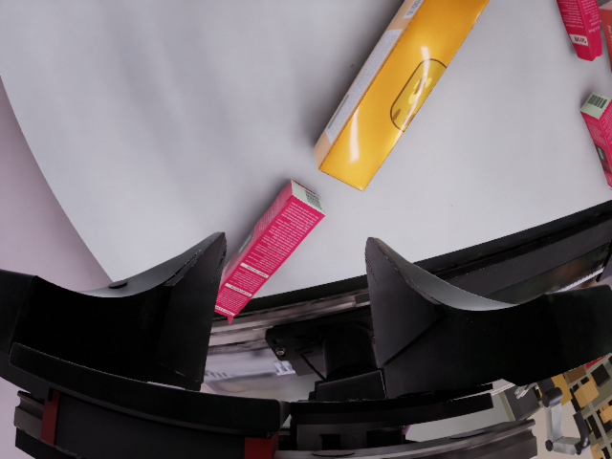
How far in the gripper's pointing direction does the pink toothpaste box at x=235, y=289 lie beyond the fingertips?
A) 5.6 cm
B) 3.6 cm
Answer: B
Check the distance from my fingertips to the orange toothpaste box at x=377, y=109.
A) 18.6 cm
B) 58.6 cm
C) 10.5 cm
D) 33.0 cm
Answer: C
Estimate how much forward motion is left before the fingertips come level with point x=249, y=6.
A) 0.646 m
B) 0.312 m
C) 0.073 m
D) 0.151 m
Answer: D
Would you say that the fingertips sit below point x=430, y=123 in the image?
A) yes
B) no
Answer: A
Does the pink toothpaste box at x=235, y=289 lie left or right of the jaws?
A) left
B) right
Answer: A
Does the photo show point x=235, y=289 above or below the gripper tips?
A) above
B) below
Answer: B
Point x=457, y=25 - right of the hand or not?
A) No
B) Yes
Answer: B
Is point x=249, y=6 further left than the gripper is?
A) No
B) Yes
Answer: B
